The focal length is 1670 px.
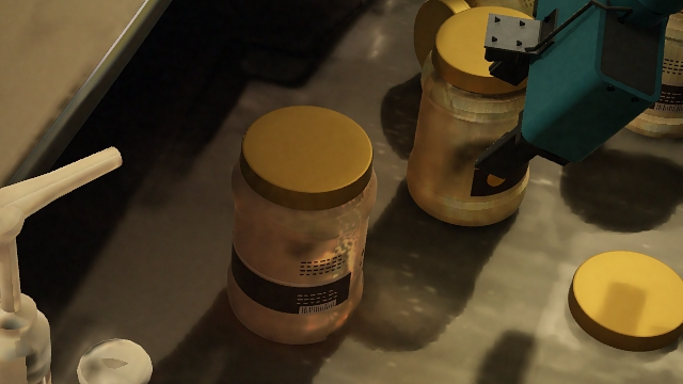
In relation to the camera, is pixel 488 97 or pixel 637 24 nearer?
pixel 637 24

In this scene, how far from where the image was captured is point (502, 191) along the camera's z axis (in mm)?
1305

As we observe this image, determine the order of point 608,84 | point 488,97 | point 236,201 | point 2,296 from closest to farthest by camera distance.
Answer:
point 2,296 → point 608,84 → point 236,201 → point 488,97

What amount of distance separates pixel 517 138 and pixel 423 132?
24.2 cm

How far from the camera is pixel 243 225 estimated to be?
1166 mm

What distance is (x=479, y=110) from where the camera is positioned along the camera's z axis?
1236 mm

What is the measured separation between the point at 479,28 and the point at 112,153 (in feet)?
1.75

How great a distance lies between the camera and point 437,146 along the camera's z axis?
1.28 metres

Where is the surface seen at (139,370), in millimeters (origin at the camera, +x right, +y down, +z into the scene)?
(-89, 79, 738)

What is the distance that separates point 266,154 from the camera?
1142 mm

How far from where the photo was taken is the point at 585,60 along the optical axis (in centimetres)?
99.2

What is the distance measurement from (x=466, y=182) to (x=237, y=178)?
0.22 metres

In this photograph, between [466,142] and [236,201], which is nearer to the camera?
[236,201]

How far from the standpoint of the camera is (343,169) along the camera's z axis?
1137mm

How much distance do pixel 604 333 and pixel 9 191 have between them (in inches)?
24.02

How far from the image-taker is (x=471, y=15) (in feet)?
4.18

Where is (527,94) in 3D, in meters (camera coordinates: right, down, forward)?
(0.117, -0.062, 1.054)
